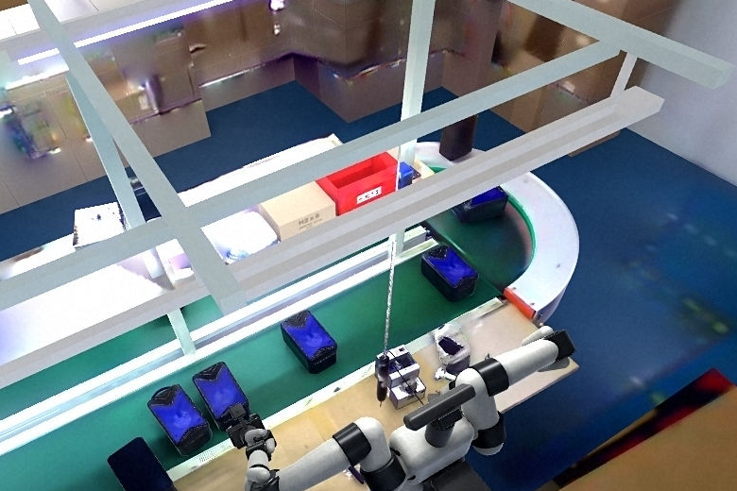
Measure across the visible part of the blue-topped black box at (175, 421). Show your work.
Actual size ≈ 13.9 cm
Edge pixels: (163, 430), (196, 407)
Size in pixels = sqrt((196 - 163)^2 + (430 - 407)^2) = 40 px
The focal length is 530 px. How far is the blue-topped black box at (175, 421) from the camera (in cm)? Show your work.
Distance = focal length * actual size / size in pixels = 530 * 13.9 / 40 = 184.2 cm
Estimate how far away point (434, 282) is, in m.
2.298
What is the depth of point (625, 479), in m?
2.025
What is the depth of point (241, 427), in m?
1.672
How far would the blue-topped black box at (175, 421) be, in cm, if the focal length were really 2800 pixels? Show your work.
Distance = focal length * actual size / size in pixels = 2800 * 13.9 / 40 = 973.0 cm
